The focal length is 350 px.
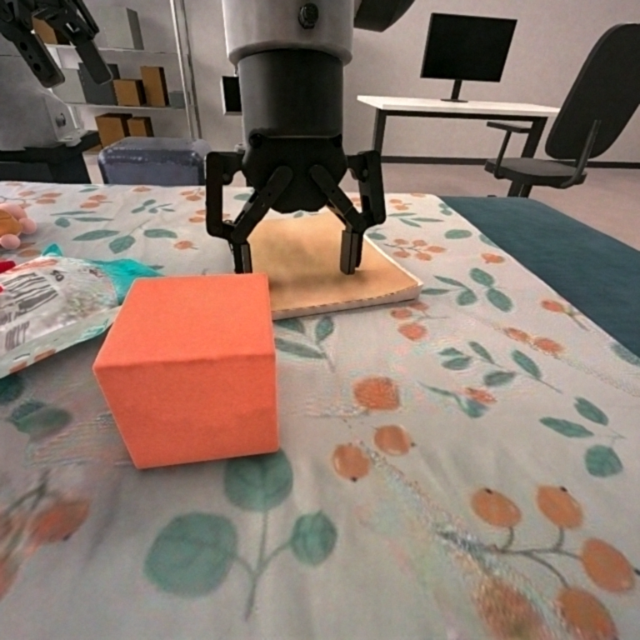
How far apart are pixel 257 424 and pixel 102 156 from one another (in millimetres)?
755

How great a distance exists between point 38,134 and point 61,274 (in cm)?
61.8

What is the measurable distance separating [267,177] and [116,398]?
0.623 feet

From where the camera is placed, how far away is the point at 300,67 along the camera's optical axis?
0.732 ft

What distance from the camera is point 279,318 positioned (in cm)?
28.3

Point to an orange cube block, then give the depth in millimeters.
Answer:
[210, 397], 154 millimeters

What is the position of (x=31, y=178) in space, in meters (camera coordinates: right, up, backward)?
(-0.543, 0.266, -0.665)

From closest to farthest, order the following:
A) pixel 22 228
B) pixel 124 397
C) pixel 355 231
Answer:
1. pixel 124 397
2. pixel 355 231
3. pixel 22 228

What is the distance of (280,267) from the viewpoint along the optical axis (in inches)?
13.02

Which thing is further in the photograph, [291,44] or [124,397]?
[291,44]

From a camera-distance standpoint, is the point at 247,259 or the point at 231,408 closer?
the point at 231,408

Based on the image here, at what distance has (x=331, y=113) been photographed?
244 millimetres

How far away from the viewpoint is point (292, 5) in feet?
0.674

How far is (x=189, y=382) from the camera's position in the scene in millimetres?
147

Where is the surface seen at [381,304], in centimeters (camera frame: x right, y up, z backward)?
(5.3, 1.3, -30.8)

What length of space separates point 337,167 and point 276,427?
0.677 ft

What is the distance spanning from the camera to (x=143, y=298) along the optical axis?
17.4 centimetres

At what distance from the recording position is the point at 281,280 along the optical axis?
31.2 cm
